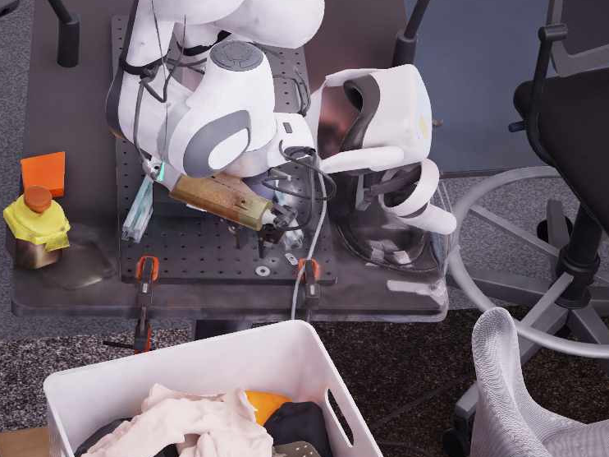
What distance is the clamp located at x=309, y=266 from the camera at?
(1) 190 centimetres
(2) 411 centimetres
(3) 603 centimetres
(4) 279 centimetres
(4)
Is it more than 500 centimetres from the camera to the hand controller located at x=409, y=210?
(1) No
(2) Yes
(1)
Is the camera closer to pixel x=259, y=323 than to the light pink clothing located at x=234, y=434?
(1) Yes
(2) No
(2)
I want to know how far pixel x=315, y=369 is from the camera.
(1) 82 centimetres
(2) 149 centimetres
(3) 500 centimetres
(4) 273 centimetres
(4)
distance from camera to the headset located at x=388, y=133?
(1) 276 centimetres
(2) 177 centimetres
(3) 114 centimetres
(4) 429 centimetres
(1)
